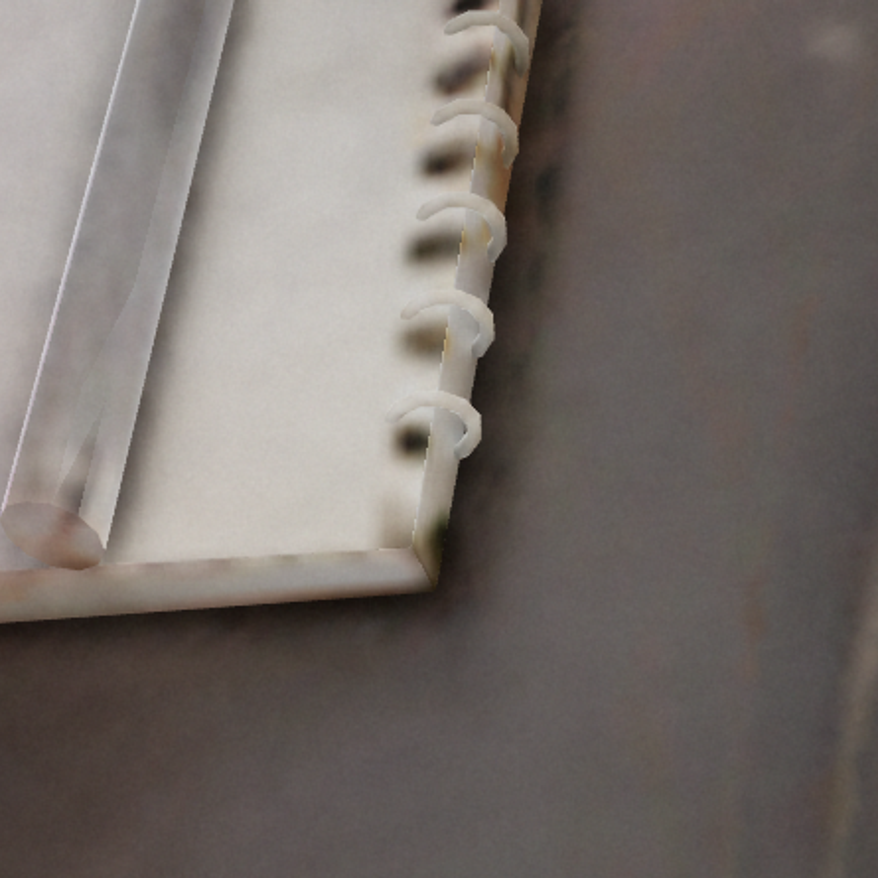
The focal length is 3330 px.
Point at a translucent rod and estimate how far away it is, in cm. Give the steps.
Location: (56, 523)
Edges: (65, 265), (165, 289)
Size in pixels = sqrt((165 - 65)^2 + (289 - 265)^2) = 103 px
Physical size ≈ 1.0 cm
Depth = focal length * physical size / size in pixels = 3330 * 1.0 / 103 = 32.3 cm
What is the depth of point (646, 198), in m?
0.325
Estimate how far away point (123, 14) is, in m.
0.356
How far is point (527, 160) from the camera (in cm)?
33.5
